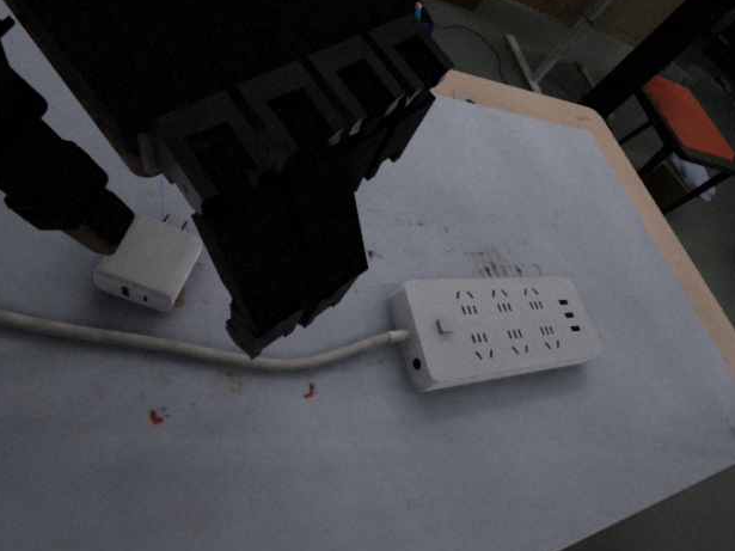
> Going by depth from the camera, is the white power strip at (x=504, y=337) the nearer one relative to the white usb wall charger at (x=161, y=246)? (yes/no)
No.
> What's the camera's distance to the spot at pixel (x=697, y=305)? Give it in centimeters. Leave out the unit.
64.2
> Give me the depth of the spot at pixel (x=324, y=265). Give it in centimeters. Leave out the unit.
17.6
> Let me know the depth of the spot at pixel (x=372, y=10). Give it in centimeters. Leave out the unit.
16.5
